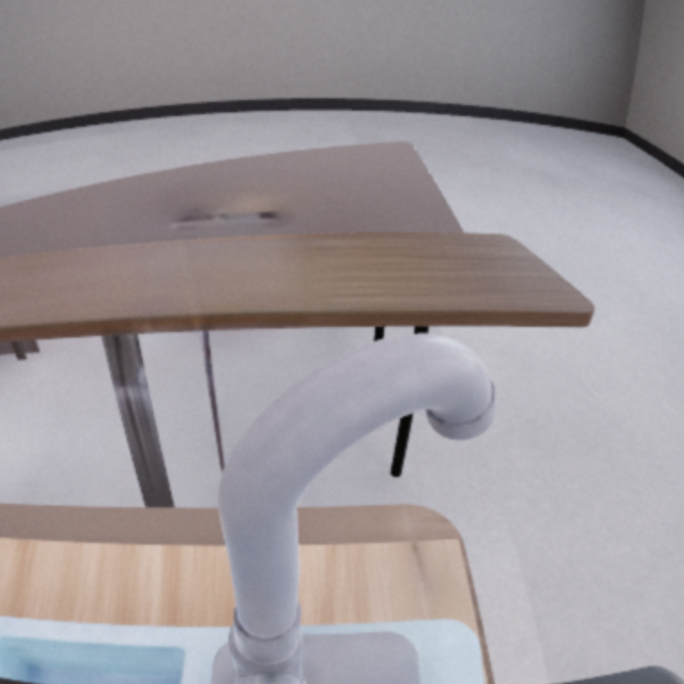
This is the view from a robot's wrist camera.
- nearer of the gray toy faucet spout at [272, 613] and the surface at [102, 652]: The gray toy faucet spout at [272, 613]
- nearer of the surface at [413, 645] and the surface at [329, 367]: The surface at [329, 367]
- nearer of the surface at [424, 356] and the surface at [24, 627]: The surface at [424, 356]
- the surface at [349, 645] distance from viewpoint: 8.5 in
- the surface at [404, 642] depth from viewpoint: 8.6 in
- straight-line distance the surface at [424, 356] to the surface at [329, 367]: 0.9 in
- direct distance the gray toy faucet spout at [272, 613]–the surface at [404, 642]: 3.8 in
